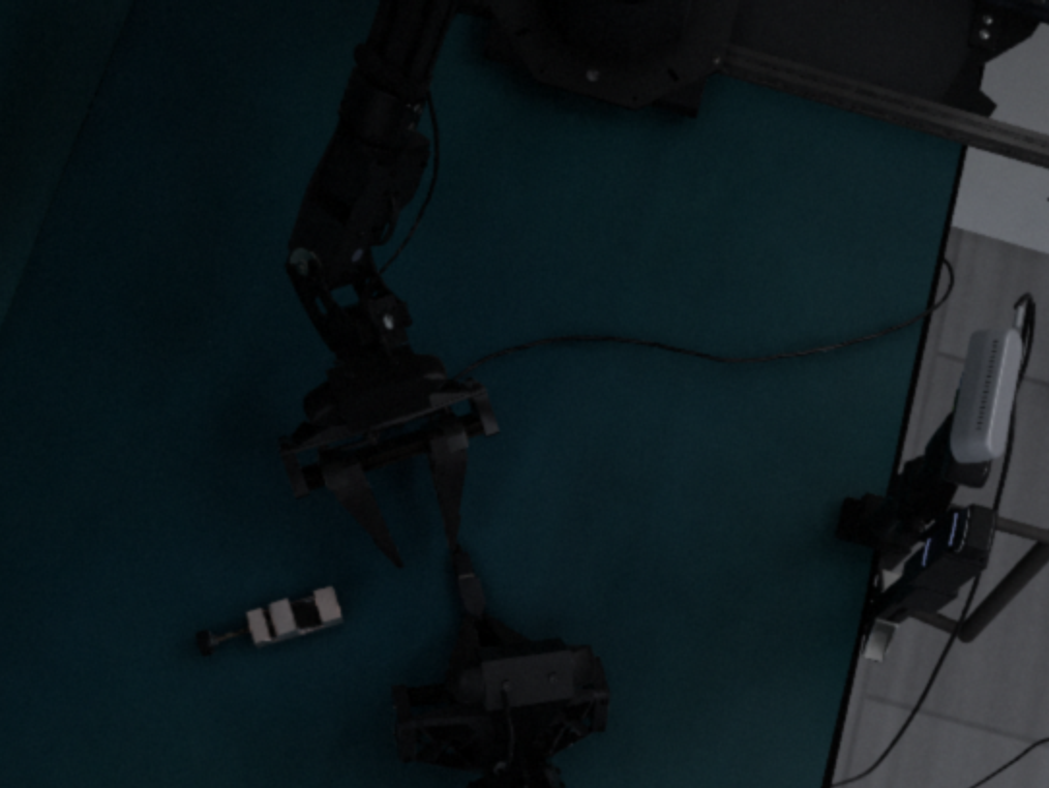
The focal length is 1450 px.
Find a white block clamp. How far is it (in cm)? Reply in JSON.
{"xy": [320, 606], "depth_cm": 106.3}
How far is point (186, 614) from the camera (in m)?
1.072
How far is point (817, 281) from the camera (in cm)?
121.0
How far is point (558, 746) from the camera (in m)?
1.043
